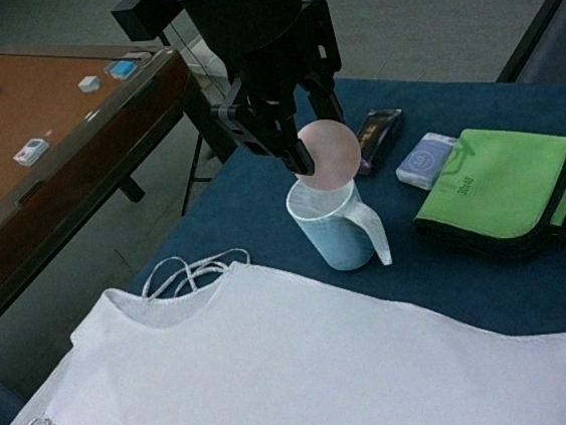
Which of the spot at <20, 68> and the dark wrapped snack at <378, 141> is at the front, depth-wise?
the dark wrapped snack at <378, 141>
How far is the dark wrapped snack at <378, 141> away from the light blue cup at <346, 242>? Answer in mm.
roughly 200 millimetres
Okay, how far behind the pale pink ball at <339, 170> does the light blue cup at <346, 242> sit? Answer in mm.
roughly 134 millimetres
